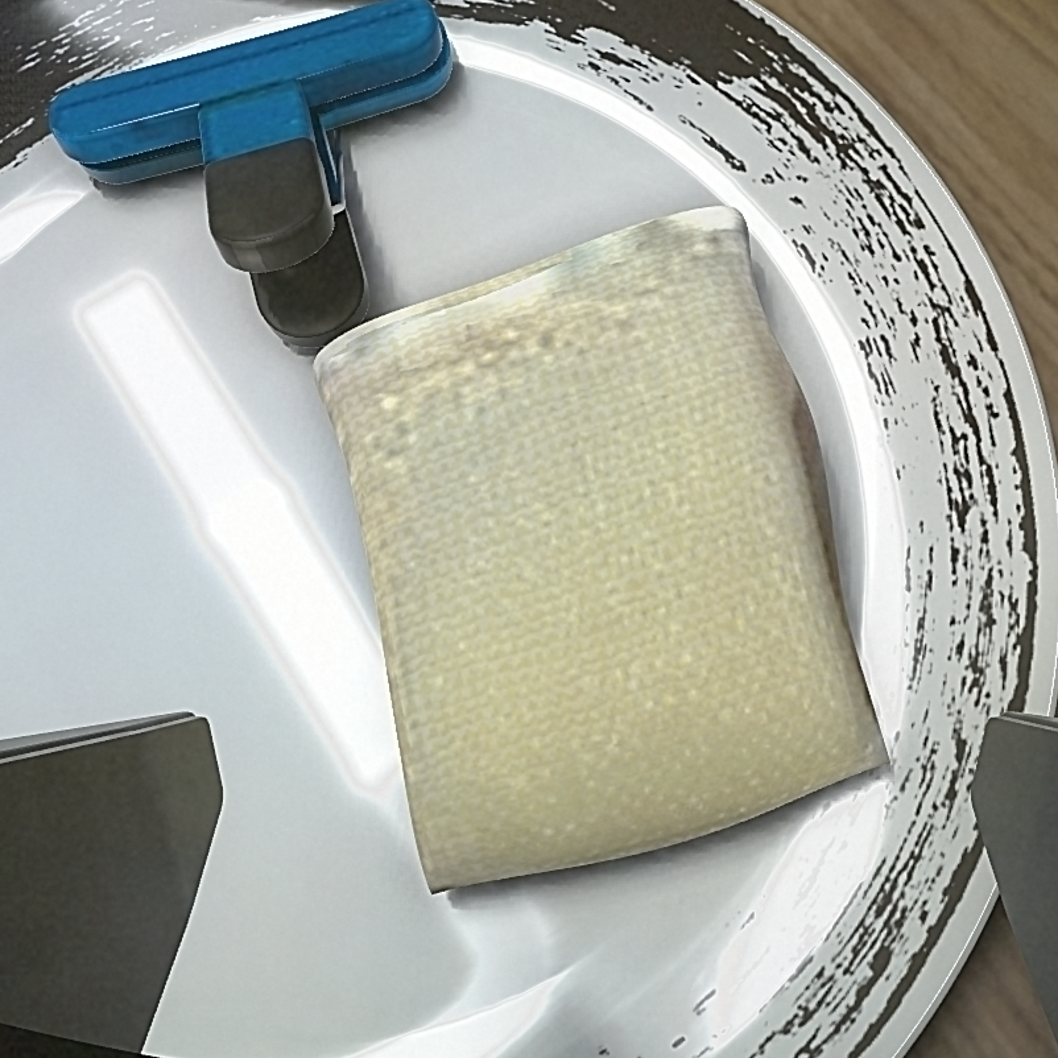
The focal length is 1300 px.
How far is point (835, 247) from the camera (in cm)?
25.1
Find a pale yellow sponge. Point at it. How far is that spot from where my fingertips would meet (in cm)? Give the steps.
Where the fingertips would meet: pixel (597, 752), depth ≈ 12.6 cm
Pale yellow sponge: pixel (596, 458), depth ≈ 21.4 cm
Forward = object depth - fingertip depth = 21.4 - 12.6 = 8.8 cm
Right of the fingertips ≈ 0.1 cm
Down from the fingertips ≈ -2.4 cm
Total distance = √(forward² + right² + down²) = √(8.8² + 0.1² + (-2.4)²) = 9.1 cm
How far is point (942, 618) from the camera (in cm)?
22.4
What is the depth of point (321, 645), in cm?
23.2
